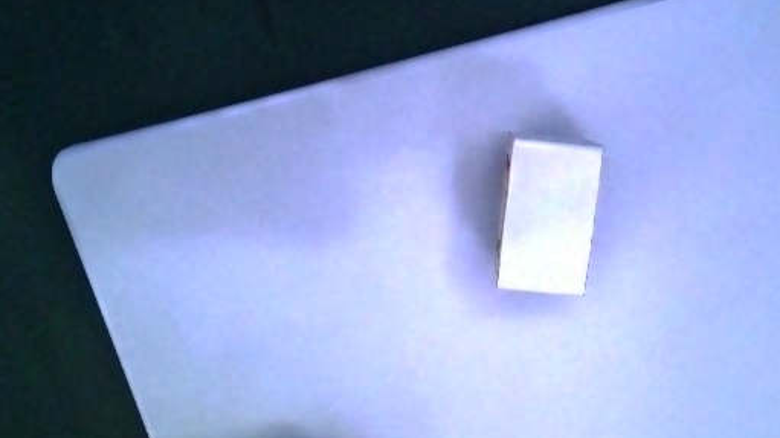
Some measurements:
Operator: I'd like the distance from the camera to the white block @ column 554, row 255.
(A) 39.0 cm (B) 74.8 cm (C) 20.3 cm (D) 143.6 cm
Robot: (C) 20.3 cm
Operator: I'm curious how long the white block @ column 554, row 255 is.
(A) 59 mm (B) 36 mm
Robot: (B) 36 mm
